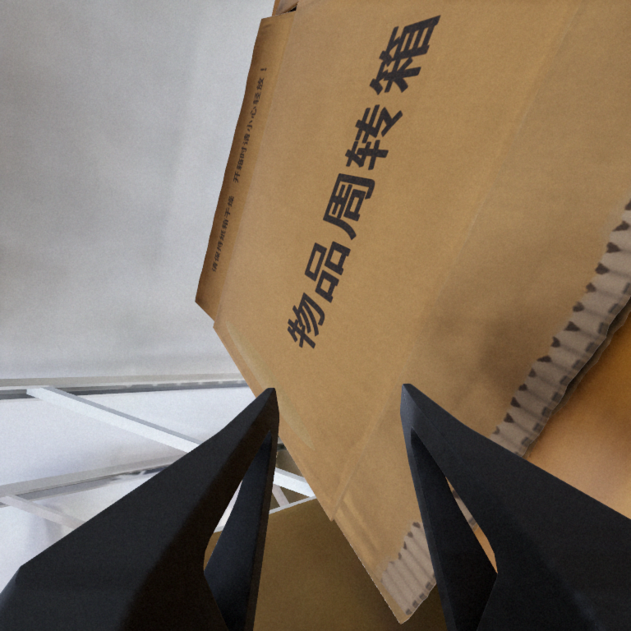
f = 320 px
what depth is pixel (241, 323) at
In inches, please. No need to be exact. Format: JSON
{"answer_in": 13}
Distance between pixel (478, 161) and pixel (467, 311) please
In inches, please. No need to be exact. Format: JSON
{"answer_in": 3}
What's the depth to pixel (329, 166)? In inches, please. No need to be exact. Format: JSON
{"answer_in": 9}
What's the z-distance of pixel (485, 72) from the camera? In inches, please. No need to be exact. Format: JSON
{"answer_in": 6}
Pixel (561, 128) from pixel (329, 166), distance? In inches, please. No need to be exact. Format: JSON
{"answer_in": 6}
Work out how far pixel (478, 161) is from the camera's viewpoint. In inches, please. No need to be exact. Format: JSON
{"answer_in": 6}
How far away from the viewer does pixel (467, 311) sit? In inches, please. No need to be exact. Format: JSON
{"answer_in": 6}
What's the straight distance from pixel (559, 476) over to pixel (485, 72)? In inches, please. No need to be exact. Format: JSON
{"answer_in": 7}
